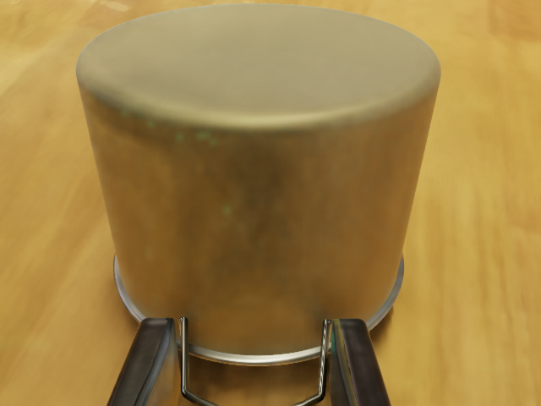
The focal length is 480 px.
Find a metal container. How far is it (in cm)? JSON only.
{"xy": [302, 171], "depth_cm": 9.3}
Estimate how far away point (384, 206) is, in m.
0.110
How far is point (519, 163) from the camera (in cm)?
21.6
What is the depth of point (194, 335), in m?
0.123
